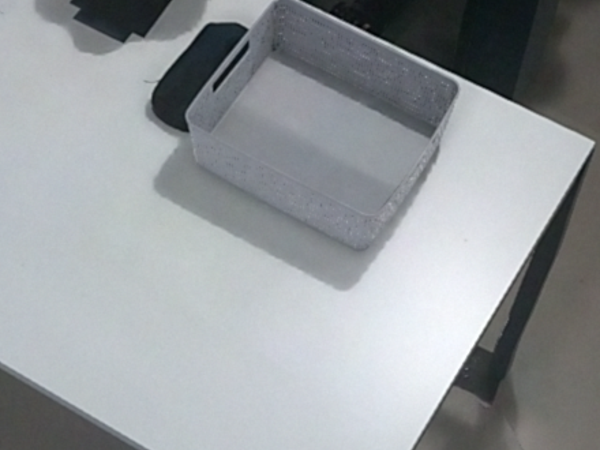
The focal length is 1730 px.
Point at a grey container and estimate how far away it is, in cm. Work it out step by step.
Location: (371, 150)
Edge pixels: (270, 207), (361, 34)
Size in the image = √((361 − 270)² + (207 − 34)²) = 195 px
Real size ≈ 30.8 cm
Distance from the camera = focal length × real size ÷ size in the image = 1730 × 30.8 ÷ 195 = 273.3 cm
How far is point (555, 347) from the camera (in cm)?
335.8
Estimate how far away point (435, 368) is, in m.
2.521
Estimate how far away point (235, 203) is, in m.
2.678
